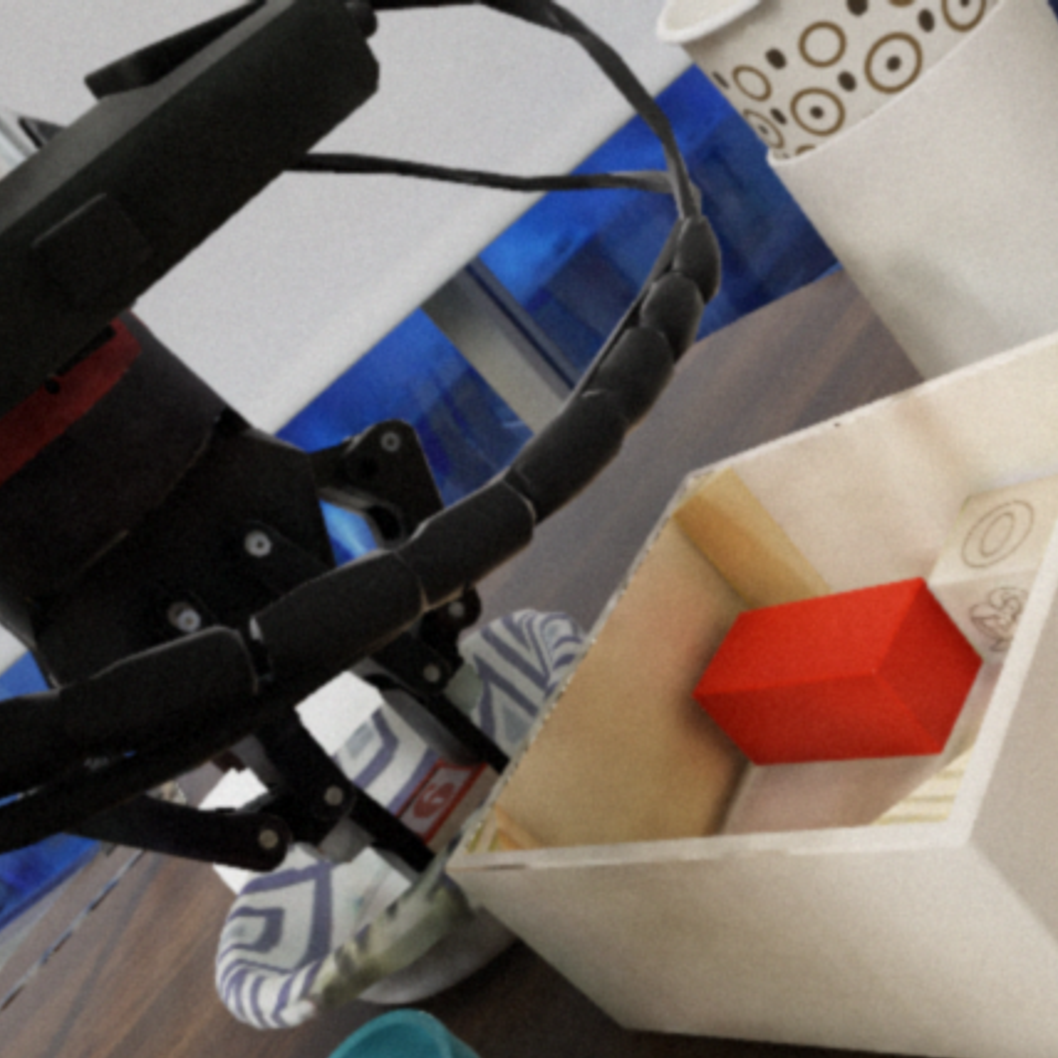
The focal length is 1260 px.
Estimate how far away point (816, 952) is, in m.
0.217
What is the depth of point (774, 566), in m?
0.336
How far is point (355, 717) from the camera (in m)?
0.527
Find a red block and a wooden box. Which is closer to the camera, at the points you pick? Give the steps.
Red block: pixel (875, 702), depth ≈ 27.5 cm
Wooden box: pixel (940, 945), depth ≈ 19.5 cm
Depths: 19.5 < 27.5
Closer: wooden box
